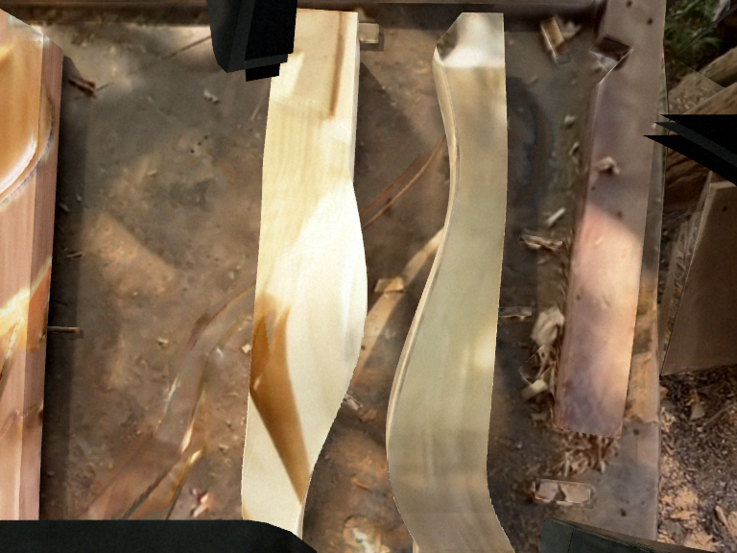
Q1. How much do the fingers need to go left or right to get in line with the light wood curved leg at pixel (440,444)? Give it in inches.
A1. 1.4 in to the right, approximately.

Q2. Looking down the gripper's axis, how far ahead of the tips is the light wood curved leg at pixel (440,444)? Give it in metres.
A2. Roughly 0.112 m.

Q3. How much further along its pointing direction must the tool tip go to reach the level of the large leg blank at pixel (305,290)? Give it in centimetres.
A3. Around 14.5 cm forward.

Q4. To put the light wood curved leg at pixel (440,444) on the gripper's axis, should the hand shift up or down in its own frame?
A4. For pointing at the light wood curved leg at pixel (440,444), the required vertical shift in the tool frame is down.

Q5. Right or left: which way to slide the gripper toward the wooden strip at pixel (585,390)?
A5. The answer is right.

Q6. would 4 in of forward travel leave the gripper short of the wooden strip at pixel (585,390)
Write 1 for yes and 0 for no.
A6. 1

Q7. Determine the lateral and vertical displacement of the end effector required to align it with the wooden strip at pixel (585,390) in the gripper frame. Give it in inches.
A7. It's 5.3 in to the right and 2.9 in down in the gripper's frame.

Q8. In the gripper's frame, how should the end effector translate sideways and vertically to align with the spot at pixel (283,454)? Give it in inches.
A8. The alignment correction needed for the spot at pixel (283,454) in the gripper's own frame is 2.1 in to the left and 3.5 in down.

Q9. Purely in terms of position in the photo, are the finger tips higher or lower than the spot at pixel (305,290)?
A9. The finger tips are lower in the photo.

